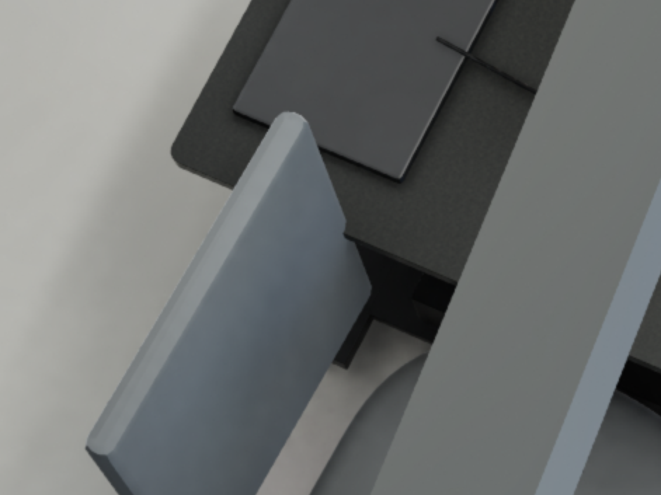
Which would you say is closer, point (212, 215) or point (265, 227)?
point (265, 227)

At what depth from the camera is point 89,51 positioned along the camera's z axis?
4709 mm

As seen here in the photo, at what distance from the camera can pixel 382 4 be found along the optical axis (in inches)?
152.54

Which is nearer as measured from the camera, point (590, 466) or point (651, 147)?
point (651, 147)

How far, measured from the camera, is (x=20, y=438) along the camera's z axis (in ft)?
14.803

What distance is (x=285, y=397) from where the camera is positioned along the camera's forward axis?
152.54 inches

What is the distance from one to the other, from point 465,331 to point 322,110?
215.8 cm

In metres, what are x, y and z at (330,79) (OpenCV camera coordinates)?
(0.000, -0.200, 3.850)

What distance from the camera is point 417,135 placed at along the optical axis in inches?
149.87

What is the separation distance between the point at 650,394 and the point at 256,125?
70.4cm

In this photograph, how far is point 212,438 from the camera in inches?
145.27

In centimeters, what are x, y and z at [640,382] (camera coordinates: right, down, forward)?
(40.6, 17.6, 422.6)

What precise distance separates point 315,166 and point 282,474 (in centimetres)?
93.2

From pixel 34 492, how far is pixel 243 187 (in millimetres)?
1109

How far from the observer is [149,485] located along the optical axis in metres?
3.562

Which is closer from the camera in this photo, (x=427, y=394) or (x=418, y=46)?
(x=427, y=394)

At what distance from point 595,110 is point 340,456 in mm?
2245

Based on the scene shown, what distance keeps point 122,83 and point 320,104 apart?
0.892 meters

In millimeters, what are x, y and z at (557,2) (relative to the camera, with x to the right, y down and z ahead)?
(271, -293, 3859)

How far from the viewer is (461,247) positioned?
376.7 cm

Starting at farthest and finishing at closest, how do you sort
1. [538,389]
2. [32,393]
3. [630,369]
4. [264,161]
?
[32,393] > [630,369] > [264,161] > [538,389]

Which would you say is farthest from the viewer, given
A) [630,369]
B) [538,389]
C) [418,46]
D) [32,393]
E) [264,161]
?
[32,393]

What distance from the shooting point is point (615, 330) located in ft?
5.651
